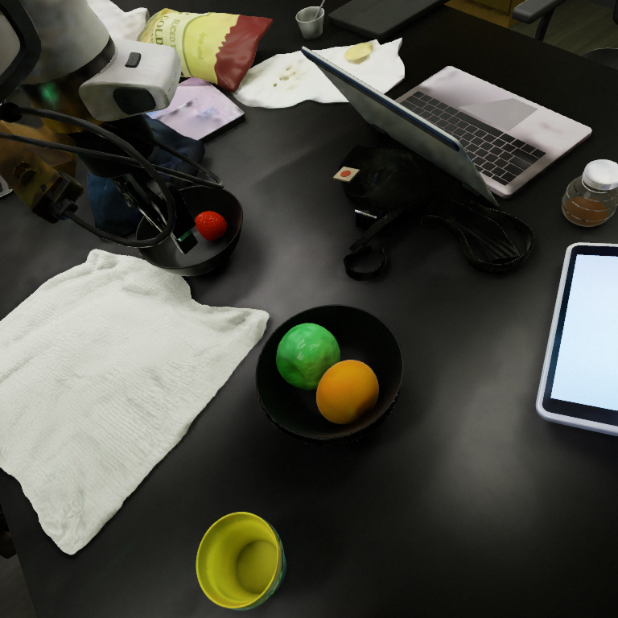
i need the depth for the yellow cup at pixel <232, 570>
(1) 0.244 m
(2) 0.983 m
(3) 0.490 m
3

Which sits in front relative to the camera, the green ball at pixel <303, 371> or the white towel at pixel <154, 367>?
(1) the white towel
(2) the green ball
2

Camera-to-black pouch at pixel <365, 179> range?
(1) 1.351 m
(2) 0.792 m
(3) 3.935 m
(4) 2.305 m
2

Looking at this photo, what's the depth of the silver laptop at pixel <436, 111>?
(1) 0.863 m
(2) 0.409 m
1

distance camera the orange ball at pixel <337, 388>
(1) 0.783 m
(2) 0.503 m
2

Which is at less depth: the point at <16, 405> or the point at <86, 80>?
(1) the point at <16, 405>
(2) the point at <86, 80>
2

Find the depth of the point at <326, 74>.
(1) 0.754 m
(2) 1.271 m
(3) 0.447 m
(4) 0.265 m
1

